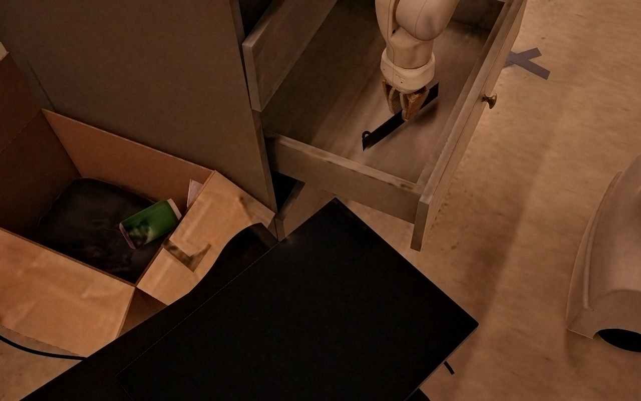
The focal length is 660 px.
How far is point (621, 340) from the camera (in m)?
1.404
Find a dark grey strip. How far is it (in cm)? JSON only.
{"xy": [390, 125], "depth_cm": 127.1}
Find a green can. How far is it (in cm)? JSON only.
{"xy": [147, 220], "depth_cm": 137.6}
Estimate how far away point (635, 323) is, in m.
1.298
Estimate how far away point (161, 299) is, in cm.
119.1
